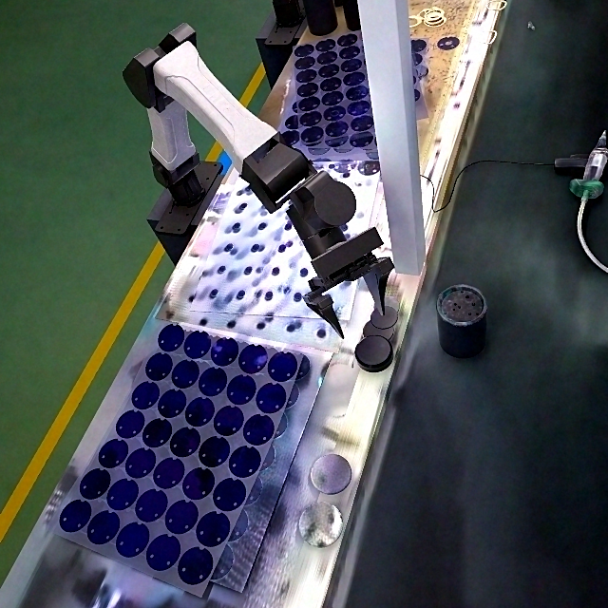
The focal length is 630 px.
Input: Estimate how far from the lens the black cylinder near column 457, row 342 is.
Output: Estimated at 92.2 cm.
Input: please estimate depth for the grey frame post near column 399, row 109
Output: Roughly 78.1 cm from the viewpoint.
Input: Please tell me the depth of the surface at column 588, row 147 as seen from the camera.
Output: Approximately 115.3 cm.
